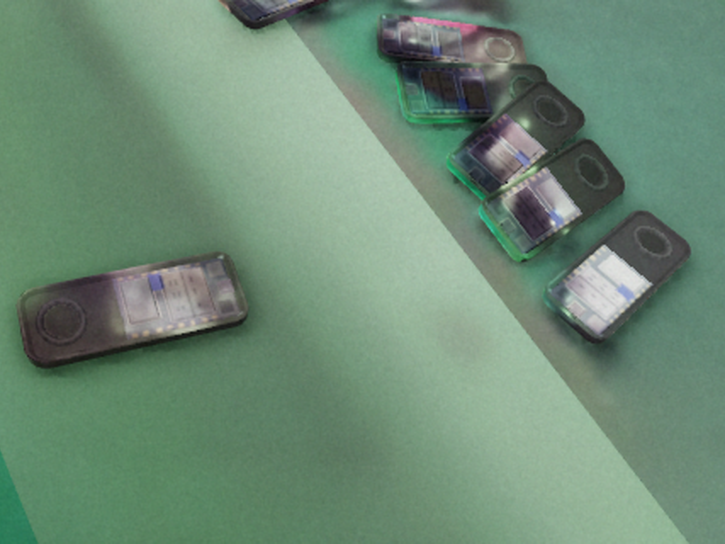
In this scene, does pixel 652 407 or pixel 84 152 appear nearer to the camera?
pixel 652 407

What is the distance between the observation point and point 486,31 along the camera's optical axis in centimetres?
62.9

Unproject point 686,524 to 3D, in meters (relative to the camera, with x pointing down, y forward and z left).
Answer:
(0.131, 0.428, -0.169)

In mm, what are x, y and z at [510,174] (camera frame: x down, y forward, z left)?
(-64, 539, -96)

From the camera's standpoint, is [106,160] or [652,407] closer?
[652,407]

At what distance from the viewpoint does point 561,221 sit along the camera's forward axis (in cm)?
52.4

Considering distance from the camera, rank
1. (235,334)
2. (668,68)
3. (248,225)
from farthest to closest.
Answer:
1. (668,68)
2. (248,225)
3. (235,334)

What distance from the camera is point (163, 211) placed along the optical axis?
0.490 metres

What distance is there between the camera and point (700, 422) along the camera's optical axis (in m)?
0.466

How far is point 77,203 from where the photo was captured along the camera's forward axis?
0.483 metres

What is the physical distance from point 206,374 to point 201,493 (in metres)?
0.063

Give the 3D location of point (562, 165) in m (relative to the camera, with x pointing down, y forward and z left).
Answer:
(-0.070, 0.544, -0.132)

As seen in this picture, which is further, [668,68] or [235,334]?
[668,68]

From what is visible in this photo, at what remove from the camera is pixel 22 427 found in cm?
40.2

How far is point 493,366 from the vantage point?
0.465 meters

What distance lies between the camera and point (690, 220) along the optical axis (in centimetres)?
56.0

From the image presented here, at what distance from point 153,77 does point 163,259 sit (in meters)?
0.148

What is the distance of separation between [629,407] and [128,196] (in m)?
0.313

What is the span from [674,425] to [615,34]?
0.348 meters

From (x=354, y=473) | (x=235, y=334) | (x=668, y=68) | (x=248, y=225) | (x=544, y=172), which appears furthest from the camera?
(x=668, y=68)

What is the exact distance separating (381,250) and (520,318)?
0.302 ft

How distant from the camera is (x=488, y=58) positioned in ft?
2.004

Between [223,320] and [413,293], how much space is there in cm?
11.3
